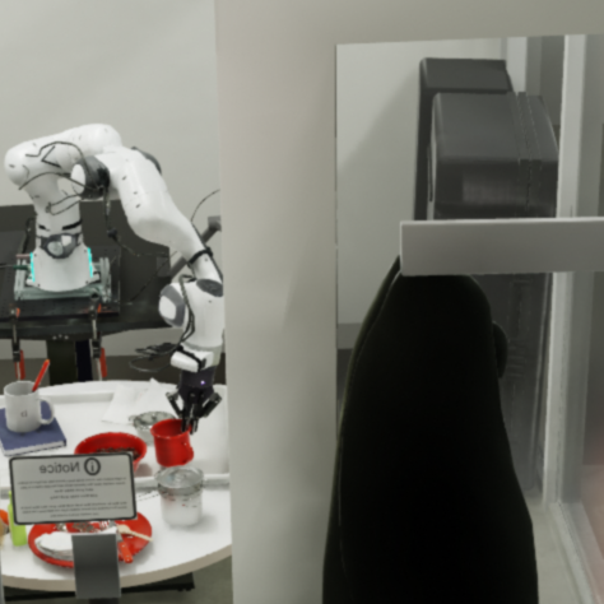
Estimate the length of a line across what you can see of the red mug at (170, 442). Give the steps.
Real span ≈ 7.9 cm
Opposite edges: (154, 444), (189, 441)
Apparent span = √((189 - 154)² + (444 - 441)²) = 35 px
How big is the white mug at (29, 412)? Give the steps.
Real span ≈ 12.0 cm
Opposite edges: (27, 381), (31, 430)
Apparent span = √((31 - 27)² + (430 - 381)²) = 49 px
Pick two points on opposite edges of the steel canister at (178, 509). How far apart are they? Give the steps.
Real span ≈ 8.8 cm
Opposite edges: (161, 512), (202, 506)
Apparent span = √((202 - 161)² + (512 - 506)²) = 41 px
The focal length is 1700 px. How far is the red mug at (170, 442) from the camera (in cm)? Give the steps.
Distance = focal length · real span / apparent span = 1700 · 7.9 / 35 = 383.7 cm
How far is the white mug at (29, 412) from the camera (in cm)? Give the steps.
Distance = focal length · real span / apparent span = 1700 · 12.0 / 49 = 416.3 cm
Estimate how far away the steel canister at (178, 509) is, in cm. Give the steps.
Distance = focal length · real span / apparent span = 1700 · 8.8 / 41 = 364.9 cm
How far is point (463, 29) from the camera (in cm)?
238.3
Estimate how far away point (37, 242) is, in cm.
430.3
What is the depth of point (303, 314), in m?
2.558
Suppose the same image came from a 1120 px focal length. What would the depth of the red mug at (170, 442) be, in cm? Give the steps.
Distance = focal length · real span / apparent span = 1120 · 7.9 / 35 = 252.8 cm
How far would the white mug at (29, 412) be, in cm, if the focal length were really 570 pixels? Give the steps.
Distance = focal length · real span / apparent span = 570 · 12.0 / 49 = 139.6 cm
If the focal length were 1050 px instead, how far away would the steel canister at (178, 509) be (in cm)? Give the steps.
Distance = focal length · real span / apparent span = 1050 · 8.8 / 41 = 225.4 cm
